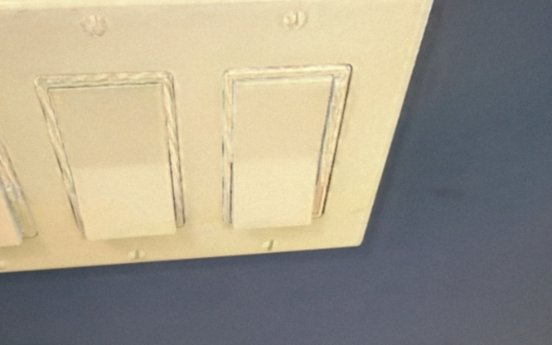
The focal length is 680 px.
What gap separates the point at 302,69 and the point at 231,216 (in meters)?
0.065

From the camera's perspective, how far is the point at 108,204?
0.660 feet

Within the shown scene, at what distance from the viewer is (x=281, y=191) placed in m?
0.207

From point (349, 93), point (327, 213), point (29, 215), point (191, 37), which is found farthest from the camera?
point (327, 213)

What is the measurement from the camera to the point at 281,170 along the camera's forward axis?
0.201m

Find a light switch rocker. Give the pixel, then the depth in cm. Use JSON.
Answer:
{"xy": [287, 192], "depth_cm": 20.8}

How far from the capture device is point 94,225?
0.206 metres

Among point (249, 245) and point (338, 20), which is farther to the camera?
point (249, 245)

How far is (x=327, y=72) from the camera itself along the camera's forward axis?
0.574ft

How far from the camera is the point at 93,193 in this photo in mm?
198

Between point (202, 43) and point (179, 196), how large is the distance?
59mm

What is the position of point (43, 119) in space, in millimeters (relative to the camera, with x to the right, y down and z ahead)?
(-60, -14, 176)

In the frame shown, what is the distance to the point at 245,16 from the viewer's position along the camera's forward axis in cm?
15.9

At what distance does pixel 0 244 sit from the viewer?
0.207m

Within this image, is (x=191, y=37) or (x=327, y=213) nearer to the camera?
(x=191, y=37)

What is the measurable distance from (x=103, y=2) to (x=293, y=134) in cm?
6.4

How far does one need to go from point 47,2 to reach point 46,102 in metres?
0.029

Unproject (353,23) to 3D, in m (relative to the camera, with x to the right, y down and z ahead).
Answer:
(0.019, -0.036, 0.165)
